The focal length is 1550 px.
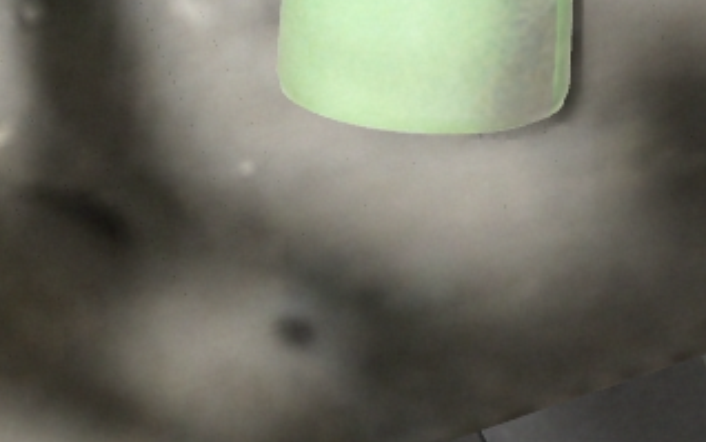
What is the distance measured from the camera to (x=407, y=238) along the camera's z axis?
0.624 ft

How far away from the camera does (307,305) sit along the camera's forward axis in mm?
194

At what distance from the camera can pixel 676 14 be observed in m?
0.179

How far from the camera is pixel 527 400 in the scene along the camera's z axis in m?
0.199

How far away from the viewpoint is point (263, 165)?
0.187 m

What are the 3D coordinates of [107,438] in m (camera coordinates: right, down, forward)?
(-0.032, 0.028, 0.202)

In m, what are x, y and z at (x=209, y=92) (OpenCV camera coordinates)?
(-0.017, -0.015, 0.184)

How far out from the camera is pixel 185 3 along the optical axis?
180 mm

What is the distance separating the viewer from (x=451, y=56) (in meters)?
0.149

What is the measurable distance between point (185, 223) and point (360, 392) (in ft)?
0.103

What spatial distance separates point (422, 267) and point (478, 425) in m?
0.024

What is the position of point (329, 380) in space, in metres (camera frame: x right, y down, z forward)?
(-0.003, 0.020, 0.198)

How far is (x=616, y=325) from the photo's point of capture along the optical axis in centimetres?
19.4

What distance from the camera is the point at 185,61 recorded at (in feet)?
0.598
